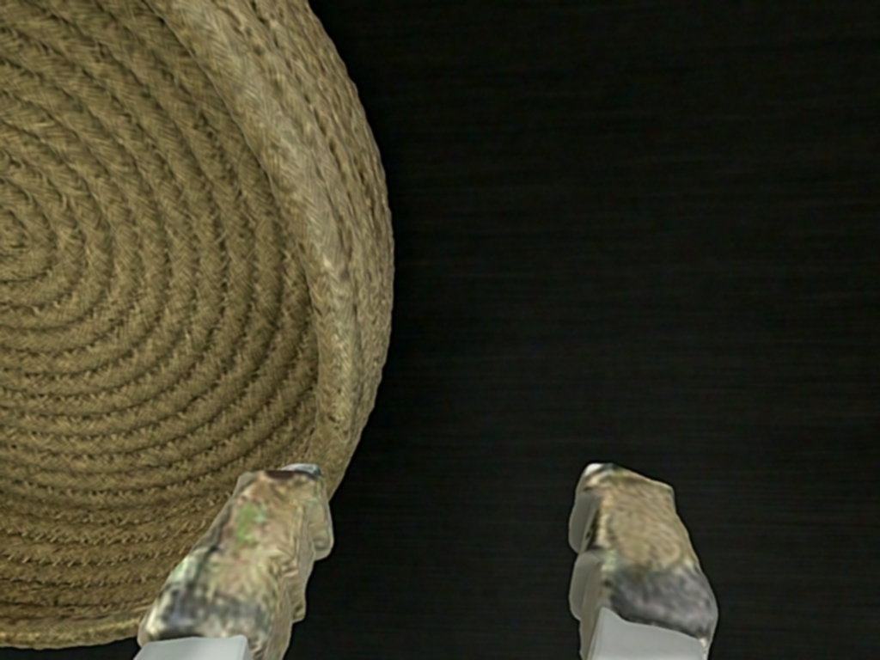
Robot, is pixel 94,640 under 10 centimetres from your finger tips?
No
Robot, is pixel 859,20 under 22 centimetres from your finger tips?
Yes
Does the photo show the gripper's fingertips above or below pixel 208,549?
Above
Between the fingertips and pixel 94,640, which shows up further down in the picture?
Pixel 94,640
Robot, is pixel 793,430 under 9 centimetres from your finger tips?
No
